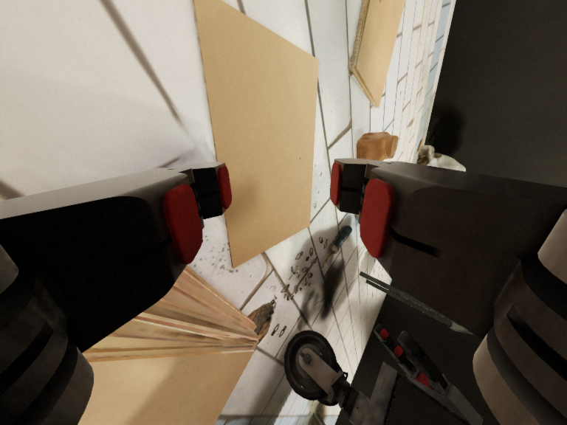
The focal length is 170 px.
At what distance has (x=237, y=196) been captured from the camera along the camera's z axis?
249mm

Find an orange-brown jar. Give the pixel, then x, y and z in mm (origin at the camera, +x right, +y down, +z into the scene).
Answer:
(374,142), at (251, -192, 472)

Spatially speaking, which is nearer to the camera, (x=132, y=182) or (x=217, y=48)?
(x=132, y=182)

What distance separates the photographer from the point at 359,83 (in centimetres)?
41.8

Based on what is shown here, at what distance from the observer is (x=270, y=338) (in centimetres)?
42.2

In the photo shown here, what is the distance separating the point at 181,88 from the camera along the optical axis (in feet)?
0.569

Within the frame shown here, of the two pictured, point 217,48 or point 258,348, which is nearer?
point 217,48

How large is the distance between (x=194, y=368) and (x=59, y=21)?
309 millimetres

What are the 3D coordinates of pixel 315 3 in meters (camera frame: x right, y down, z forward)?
(0.051, -0.332, 0.272)

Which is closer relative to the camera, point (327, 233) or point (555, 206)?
point (555, 206)

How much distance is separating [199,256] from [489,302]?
0.254m

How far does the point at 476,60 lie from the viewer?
1157 mm

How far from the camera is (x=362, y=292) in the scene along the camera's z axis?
1.156m

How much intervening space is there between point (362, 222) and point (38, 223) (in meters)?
0.111

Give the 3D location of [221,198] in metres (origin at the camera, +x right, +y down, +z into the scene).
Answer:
(-0.049, -0.011, 0.135)

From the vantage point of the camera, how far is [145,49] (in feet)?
0.488

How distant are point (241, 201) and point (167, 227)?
0.632ft

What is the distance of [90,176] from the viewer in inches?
5.64

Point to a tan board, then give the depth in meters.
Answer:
[246, 108], 0.226 meters
